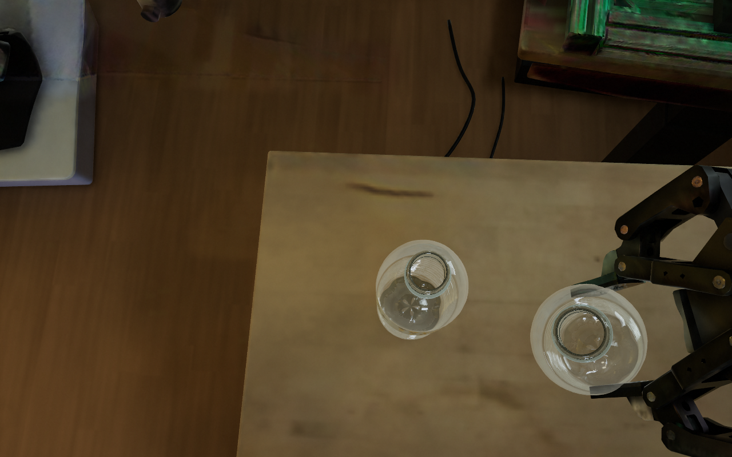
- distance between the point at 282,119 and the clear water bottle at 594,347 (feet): 4
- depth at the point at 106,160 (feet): 5
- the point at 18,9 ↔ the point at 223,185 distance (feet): 2
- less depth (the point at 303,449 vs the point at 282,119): point at 303,449
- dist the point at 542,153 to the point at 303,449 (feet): 4
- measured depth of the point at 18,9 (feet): 5
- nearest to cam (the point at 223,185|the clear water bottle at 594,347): clear water bottle at 594,347
